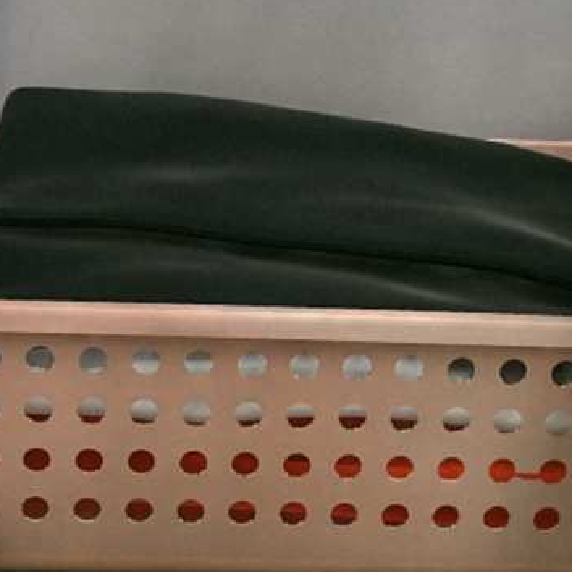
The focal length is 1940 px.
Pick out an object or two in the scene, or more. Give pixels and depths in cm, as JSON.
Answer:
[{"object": "pink basket", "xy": [120, 532], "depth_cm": 56.5}]

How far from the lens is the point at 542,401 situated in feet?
1.832

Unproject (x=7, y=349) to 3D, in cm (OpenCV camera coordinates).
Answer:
(-7.8, 1.8, 54.1)

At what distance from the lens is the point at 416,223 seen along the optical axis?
2.107ft

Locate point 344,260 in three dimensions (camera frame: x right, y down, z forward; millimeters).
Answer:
(19, -8, 635)

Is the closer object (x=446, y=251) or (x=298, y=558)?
(x=298, y=558)

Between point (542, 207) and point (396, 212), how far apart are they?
0.061 m

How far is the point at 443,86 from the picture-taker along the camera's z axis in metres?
0.756

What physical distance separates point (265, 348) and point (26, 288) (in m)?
0.099

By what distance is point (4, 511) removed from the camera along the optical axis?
56.0 cm

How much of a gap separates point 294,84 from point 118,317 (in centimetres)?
25.1

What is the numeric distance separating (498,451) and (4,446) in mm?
142

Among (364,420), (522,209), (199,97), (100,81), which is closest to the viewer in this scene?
(364,420)

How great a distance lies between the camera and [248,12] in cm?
75.9

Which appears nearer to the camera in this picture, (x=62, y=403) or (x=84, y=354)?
(x=62, y=403)

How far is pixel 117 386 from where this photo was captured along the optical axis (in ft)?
1.798

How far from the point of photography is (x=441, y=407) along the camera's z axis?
1.828ft

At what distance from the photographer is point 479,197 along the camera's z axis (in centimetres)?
67.9
